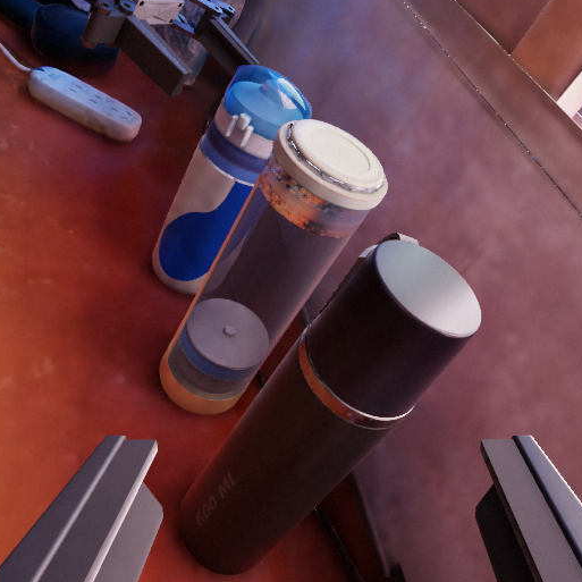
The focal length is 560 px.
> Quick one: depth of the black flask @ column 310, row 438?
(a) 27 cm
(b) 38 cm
(a) 27 cm
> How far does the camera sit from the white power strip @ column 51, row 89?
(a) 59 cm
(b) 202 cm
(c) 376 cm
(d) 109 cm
(a) 59 cm
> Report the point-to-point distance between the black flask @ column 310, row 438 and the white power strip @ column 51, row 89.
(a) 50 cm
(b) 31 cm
(a) 50 cm
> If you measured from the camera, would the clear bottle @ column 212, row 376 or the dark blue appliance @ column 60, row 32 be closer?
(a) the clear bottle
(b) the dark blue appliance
(a) the clear bottle
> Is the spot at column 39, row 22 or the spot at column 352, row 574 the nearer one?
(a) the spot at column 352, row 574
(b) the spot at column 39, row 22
(a) the spot at column 352, row 574
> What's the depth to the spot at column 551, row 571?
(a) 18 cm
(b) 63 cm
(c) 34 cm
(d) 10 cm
(d) 10 cm
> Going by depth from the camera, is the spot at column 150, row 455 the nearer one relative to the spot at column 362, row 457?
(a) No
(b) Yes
(b) Yes
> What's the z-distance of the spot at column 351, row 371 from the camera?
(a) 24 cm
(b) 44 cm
(a) 24 cm
